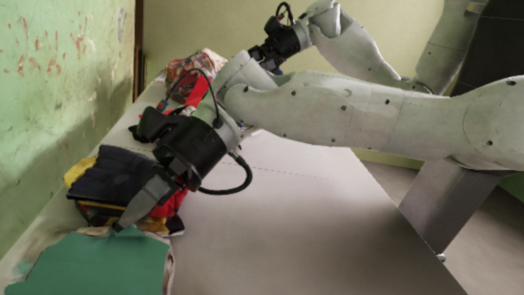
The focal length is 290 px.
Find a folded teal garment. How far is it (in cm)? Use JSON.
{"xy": [115, 270], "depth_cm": 34.5}
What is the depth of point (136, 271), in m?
0.348
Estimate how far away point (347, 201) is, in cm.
67.4
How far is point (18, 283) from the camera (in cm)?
32.7
